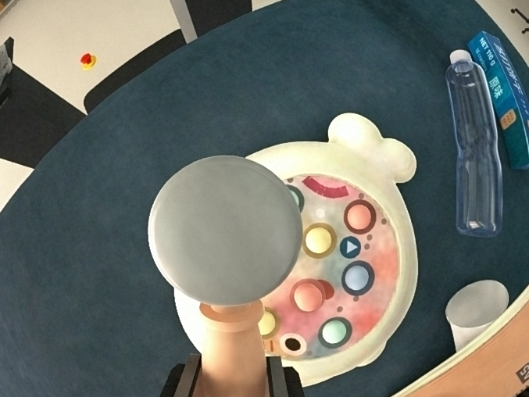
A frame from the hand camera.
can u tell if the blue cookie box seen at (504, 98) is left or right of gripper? right
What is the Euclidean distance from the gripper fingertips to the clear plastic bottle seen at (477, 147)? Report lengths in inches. 11.3 in
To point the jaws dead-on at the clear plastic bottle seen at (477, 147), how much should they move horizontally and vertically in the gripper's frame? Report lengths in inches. right by 9.3 in, up by 5.2 in
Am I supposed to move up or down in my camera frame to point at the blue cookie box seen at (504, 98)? up
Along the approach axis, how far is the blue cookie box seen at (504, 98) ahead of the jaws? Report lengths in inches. 5.1 in
